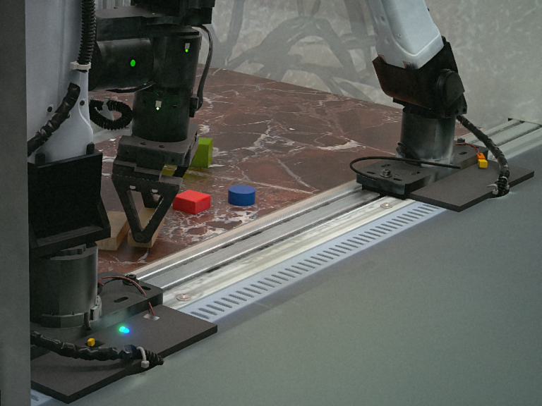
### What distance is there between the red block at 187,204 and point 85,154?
Around 0.36 metres.

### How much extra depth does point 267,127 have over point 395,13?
Around 0.32 metres.

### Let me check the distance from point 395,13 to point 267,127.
Around 0.36 metres.

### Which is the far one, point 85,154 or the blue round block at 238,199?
The blue round block at 238,199.

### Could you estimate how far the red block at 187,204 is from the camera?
Around 1.50 metres.

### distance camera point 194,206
Around 1.49 metres.

